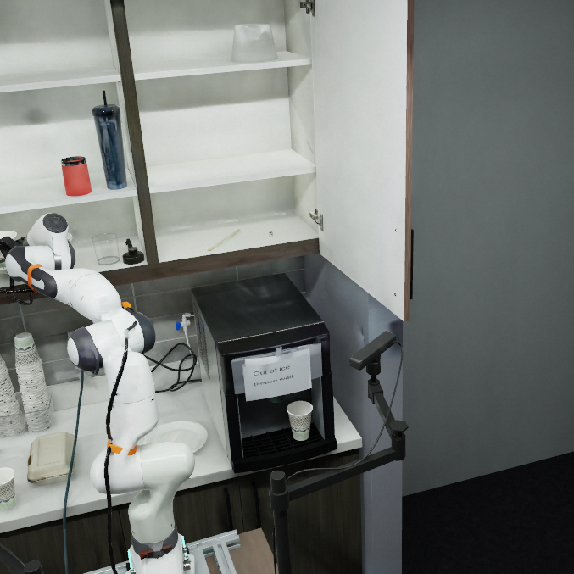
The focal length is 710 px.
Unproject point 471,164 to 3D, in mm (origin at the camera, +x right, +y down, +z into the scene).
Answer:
(765, -509, 2924)

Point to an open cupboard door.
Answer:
(362, 86)

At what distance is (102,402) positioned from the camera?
2.829m

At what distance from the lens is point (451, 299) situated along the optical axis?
314.8 centimetres

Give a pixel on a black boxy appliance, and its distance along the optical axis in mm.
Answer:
[267, 321], 2383 mm

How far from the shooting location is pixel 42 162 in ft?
7.949

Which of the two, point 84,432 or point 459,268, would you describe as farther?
point 459,268

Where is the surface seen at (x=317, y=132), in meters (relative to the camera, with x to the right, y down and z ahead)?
(0.099, -0.503, 2.308)

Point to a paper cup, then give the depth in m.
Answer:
(6, 492), 2.241 m

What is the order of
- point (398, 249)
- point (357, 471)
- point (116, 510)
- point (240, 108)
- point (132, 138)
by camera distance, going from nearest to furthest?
point (357, 471) < point (398, 249) < point (132, 138) < point (116, 510) < point (240, 108)

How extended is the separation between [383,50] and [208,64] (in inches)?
26.15

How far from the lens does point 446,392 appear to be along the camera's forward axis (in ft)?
10.945

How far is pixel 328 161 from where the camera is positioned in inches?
89.31

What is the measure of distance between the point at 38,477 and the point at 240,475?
0.654m

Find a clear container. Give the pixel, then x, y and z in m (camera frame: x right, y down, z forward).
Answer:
(108, 246), at (-0.582, -0.133, 2.329)

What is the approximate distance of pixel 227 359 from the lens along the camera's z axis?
2.220 m

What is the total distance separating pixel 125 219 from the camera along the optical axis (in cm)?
257.8

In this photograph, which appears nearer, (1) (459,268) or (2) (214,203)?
(2) (214,203)

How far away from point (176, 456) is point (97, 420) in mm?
1039

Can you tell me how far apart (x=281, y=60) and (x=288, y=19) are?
0.281 m

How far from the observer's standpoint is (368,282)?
2.162m
